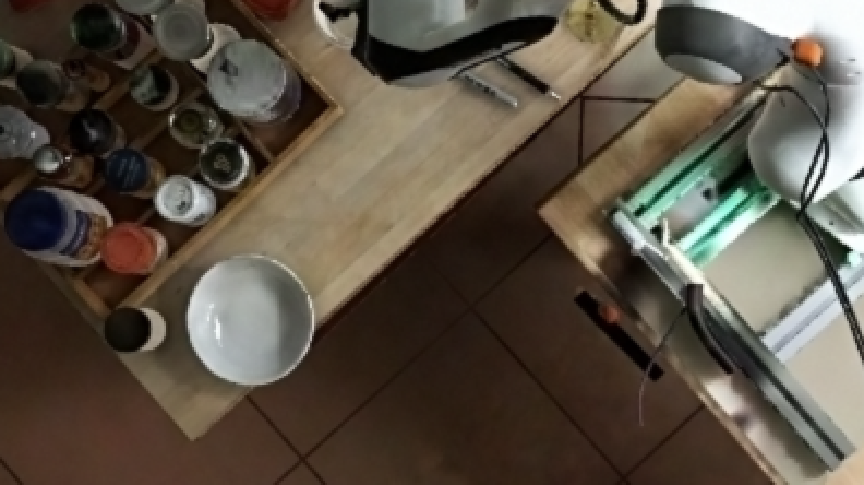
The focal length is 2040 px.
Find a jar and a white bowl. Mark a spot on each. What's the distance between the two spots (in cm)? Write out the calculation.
Jar: pixel (125, 333), depth ≈ 224.2 cm
White bowl: pixel (258, 311), depth ≈ 233.8 cm
Gap in the image plane ≈ 13.6 cm
Depth gap = 233.8 - 224.2 = 9.6 cm
Straight-line distance = √(gap in the image plane² + depth gap²) = √(13.6² + 9.6²) = 16.6 cm
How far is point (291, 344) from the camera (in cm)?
232.3
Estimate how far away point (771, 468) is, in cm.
235.6
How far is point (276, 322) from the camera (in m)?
2.33
